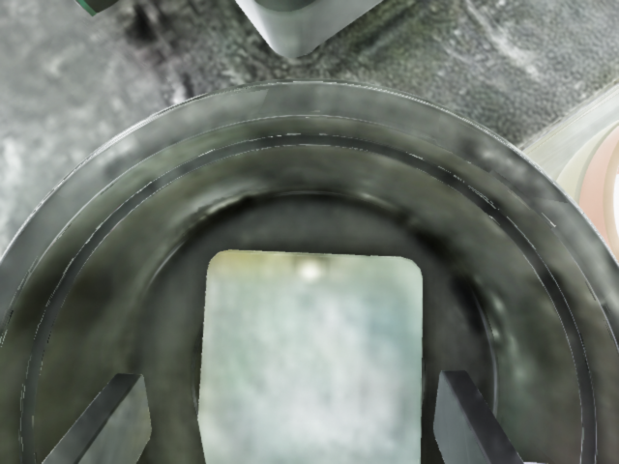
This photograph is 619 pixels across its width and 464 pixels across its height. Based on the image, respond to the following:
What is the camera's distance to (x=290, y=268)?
0.377 ft

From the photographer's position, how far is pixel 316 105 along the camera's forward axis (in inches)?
3.65

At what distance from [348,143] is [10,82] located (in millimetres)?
143

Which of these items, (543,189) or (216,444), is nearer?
(543,189)

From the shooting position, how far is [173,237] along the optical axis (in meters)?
0.13

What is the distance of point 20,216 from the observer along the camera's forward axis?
0.14 meters

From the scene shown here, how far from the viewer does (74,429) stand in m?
0.08

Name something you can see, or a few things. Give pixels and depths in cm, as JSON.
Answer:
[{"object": "beige bowl", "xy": [572, 178], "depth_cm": 21.5}]

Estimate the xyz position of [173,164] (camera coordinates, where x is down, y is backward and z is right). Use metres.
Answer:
(-0.019, -0.101, -0.039)

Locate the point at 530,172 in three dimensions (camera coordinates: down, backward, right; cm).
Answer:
(-1.5, -9.1, 5.7)

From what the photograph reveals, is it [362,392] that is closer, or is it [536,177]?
[536,177]

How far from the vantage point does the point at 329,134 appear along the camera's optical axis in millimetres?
103

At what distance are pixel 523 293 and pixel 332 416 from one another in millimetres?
70

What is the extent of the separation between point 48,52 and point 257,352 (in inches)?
5.77

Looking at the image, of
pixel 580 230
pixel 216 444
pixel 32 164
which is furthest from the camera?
pixel 32 164

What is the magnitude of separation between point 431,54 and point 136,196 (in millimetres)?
123

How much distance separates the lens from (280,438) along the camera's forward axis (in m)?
0.11

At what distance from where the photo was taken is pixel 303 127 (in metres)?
0.10
